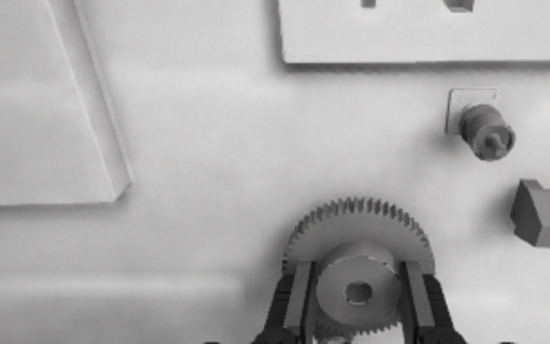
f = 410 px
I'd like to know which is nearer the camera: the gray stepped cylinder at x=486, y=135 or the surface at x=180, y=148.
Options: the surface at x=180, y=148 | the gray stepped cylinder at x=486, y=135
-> the gray stepped cylinder at x=486, y=135
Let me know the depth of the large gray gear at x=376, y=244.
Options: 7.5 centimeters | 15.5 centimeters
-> 15.5 centimeters
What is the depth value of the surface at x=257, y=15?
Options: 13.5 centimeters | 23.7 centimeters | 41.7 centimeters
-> 13.5 centimeters
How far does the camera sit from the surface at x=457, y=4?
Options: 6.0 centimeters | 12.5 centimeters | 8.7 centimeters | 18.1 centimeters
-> 12.5 centimeters
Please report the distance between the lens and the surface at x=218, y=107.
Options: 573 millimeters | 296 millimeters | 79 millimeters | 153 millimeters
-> 153 millimeters
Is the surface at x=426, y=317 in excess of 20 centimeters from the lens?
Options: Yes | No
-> No
